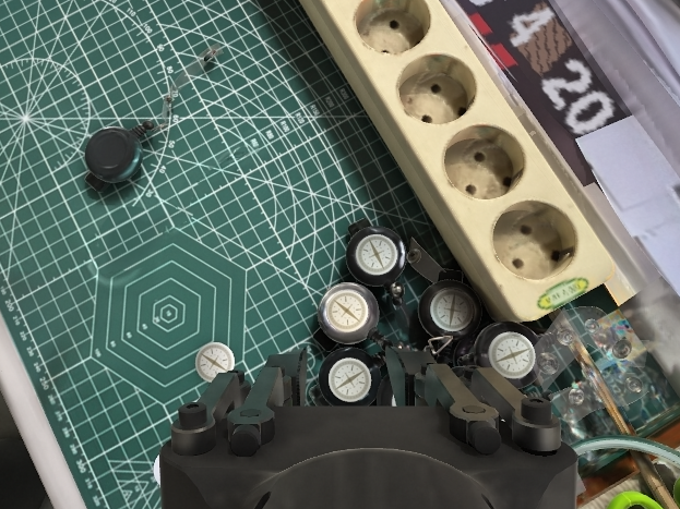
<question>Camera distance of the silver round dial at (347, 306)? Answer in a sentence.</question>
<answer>The silver round dial at (347, 306) sits about 10.6 inches away.</answer>
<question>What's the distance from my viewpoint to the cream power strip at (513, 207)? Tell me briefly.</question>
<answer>Somewhere near 10.4 inches.</answer>
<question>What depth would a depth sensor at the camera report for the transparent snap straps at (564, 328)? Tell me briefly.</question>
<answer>9.4 inches or so.</answer>
